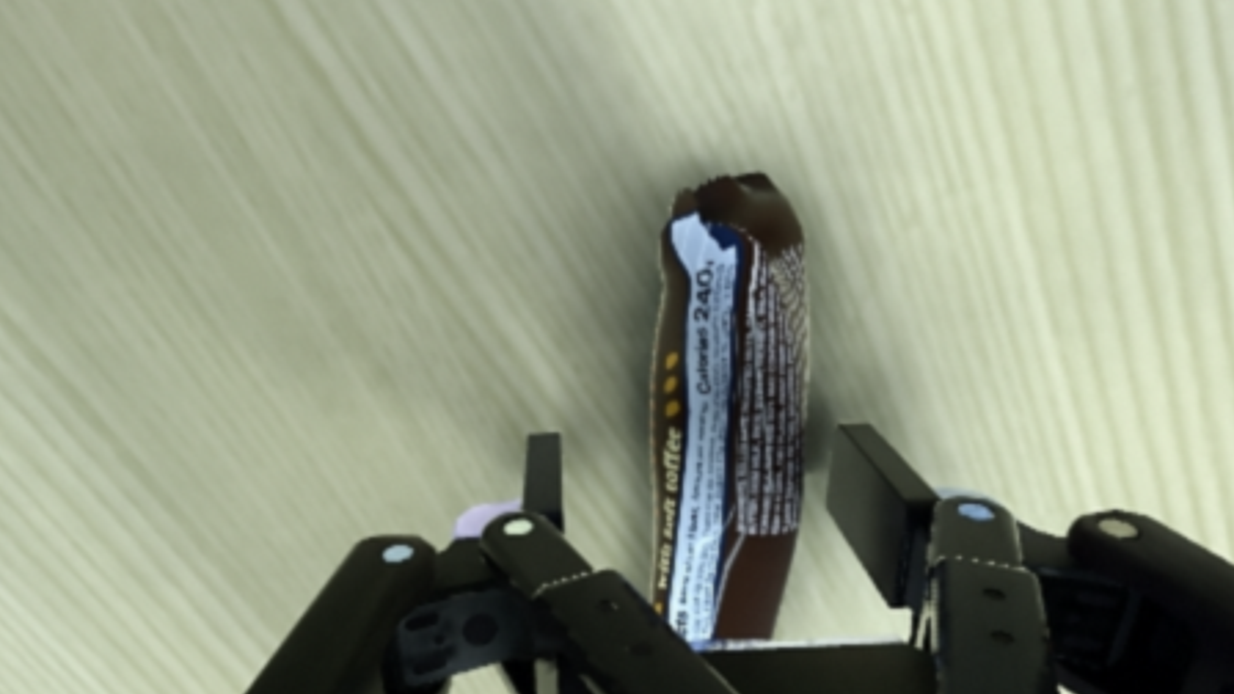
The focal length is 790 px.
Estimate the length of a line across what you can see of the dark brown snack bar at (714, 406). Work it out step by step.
Actual size ≈ 3.1 cm
Opposite edges: (650, 406), (807, 406)
Size in the image = 807 − 650 = 157 px
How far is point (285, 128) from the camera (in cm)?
15.3
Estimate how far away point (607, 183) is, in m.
0.16
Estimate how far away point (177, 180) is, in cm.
15.7
